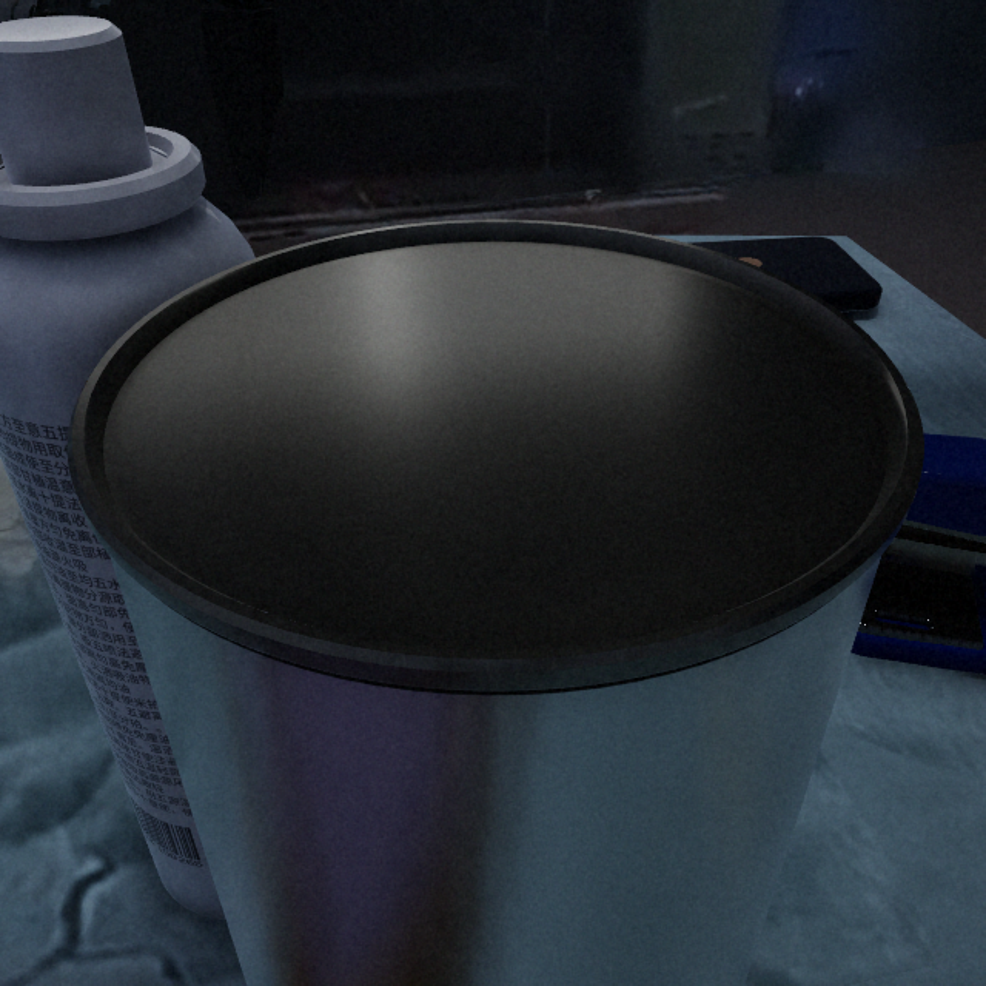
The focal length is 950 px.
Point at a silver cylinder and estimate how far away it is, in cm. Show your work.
Location: (429, 604)
Endpoints: (125, 602), (867, 602)
Span in the image = 867 - 125 = 742 px
Physical span: about 6.2 cm
Depth = focal length * physical span / span in the image = 950 * 6.2 / 742 = 7.9 cm
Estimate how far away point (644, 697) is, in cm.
7.1
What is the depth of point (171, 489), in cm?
8.5
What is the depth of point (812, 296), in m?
0.112
